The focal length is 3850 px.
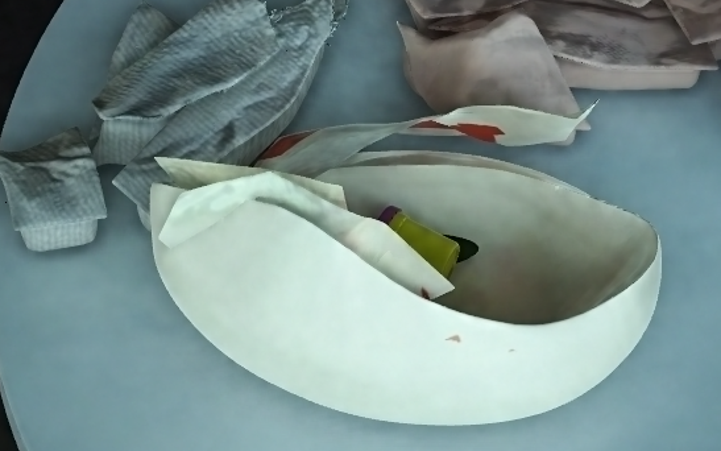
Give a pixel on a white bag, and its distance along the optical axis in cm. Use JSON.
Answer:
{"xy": [356, 306], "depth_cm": 247.6}

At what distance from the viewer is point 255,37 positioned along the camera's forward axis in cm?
273.0

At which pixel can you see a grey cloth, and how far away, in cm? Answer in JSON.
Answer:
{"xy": [179, 102], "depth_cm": 267.3}

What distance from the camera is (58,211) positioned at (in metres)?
2.65

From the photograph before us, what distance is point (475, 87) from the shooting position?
2701 millimetres

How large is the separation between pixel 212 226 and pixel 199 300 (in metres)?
0.05

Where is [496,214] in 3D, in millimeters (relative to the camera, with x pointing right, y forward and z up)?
(94, 2655, 8)

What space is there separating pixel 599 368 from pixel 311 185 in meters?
0.23

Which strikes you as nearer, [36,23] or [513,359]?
[513,359]

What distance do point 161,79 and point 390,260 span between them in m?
0.29

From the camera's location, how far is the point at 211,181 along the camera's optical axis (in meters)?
2.53

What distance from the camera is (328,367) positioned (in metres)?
2.51

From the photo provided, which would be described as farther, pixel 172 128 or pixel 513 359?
pixel 172 128

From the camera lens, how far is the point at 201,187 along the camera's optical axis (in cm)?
249.7

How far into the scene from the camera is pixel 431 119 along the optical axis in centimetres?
265.4

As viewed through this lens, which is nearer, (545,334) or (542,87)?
(545,334)

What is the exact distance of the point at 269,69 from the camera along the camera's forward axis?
8.931 feet

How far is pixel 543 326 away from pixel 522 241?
17.1 cm

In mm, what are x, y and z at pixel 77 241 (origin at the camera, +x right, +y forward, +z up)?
(-197, 2675, -11)
